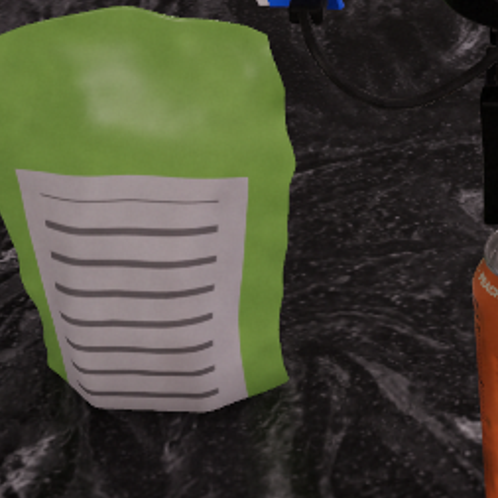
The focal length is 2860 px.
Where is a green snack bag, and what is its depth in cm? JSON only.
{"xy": [132, 278], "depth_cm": 136.3}
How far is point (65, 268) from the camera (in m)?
1.369
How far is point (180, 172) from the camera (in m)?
1.336
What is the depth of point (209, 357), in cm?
139.1
